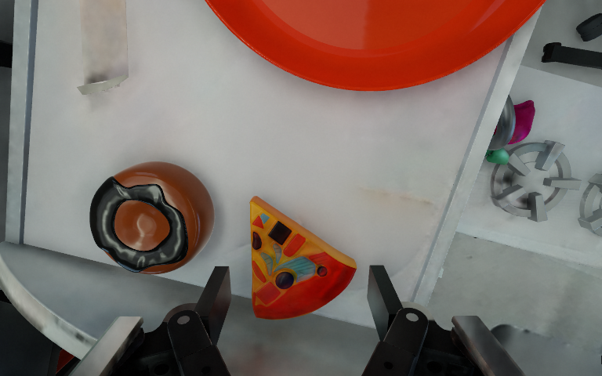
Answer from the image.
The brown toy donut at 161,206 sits 0.152 metres from the camera.
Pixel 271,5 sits 0.154 metres from the camera.
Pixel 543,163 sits 0.522 metres from the camera.
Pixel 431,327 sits 0.122 metres from the camera.
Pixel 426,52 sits 0.156 metres from the camera.
